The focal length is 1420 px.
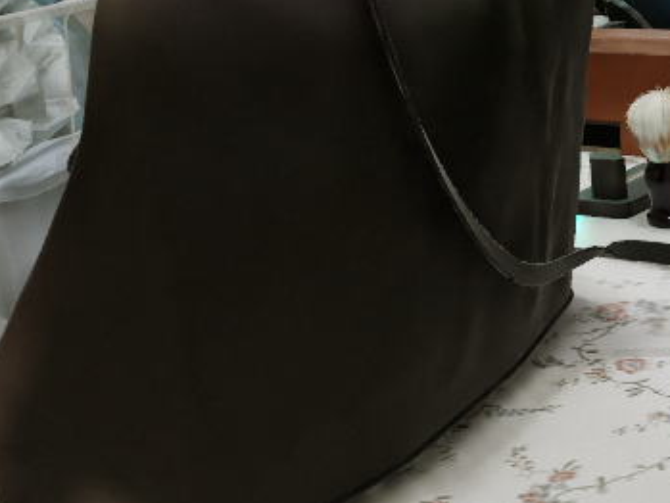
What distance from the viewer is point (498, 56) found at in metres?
0.77

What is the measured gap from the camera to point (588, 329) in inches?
37.45

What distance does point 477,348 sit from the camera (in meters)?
0.81

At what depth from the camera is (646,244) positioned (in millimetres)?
876

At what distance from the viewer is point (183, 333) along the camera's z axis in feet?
2.02

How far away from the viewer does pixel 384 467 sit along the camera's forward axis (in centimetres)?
74.5

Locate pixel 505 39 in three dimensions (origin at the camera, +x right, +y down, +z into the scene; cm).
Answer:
(9.3, -11.6, 77.4)

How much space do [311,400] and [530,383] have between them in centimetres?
23.4

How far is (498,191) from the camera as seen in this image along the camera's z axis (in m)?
0.79

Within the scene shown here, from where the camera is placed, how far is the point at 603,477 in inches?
28.86

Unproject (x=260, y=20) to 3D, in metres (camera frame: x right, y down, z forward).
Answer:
(-0.034, -0.105, 0.644)
